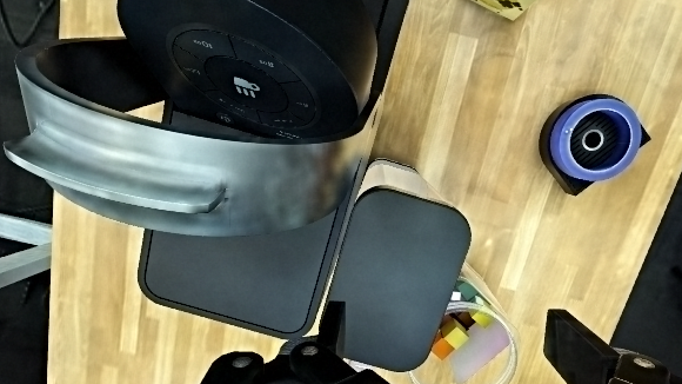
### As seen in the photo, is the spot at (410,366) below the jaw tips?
Yes.

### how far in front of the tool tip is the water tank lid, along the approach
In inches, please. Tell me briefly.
About 2.4 in along the axis.

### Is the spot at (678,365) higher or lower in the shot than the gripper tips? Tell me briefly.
In the shot, the spot at (678,365) appears lower than the gripper tips.

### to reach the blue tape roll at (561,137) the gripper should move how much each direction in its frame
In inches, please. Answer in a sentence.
It needs 8.1 in right, 3.8 in up and 12.0 in forward.

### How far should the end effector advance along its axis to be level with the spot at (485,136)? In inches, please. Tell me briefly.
Looks like 14.3 in.

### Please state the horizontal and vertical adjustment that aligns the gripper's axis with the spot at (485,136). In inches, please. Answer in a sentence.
4.9 in right and 3.9 in up should do it.

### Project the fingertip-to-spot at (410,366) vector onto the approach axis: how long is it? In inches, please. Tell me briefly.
Around 2.5 in to go.

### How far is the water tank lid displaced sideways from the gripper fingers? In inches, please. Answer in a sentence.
It's 0.8 in left.

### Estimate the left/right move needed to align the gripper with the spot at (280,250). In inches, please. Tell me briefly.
Best guess: 3.6 in left.

